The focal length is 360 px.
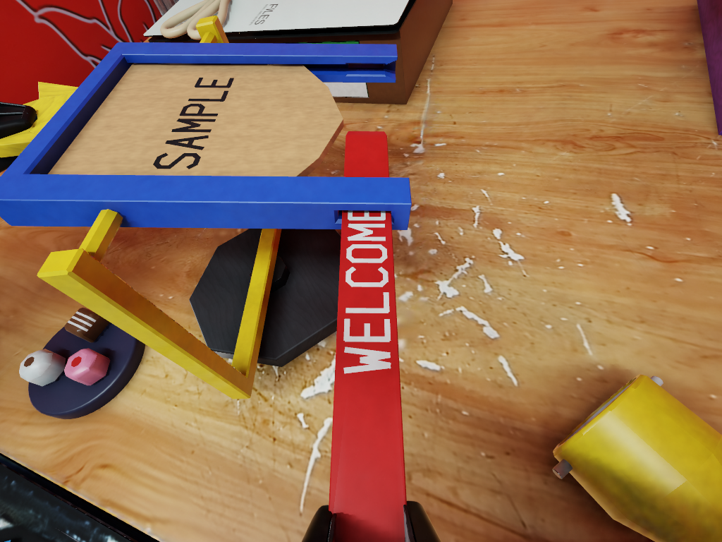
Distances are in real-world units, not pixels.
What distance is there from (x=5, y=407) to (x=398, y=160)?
372 mm

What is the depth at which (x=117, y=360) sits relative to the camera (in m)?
0.26

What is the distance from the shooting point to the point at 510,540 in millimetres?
177

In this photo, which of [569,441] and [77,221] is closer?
[77,221]

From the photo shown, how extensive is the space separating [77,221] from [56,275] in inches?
1.45

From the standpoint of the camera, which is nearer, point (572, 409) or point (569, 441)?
point (569, 441)

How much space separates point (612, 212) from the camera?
0.889ft

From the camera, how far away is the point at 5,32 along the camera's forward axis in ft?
1.71

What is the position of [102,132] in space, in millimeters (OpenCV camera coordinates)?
(-114, -61, 161)

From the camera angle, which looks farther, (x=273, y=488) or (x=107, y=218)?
(x=273, y=488)

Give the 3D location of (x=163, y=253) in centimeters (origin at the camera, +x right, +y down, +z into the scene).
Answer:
(-18.0, -1.6, 33.4)

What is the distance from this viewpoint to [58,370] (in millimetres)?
261

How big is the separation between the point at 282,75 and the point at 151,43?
0.251ft

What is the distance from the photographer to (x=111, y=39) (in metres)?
0.65

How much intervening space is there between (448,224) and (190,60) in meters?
0.20

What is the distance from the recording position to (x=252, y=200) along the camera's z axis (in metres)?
0.13

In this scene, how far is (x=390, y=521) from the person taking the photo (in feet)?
0.27

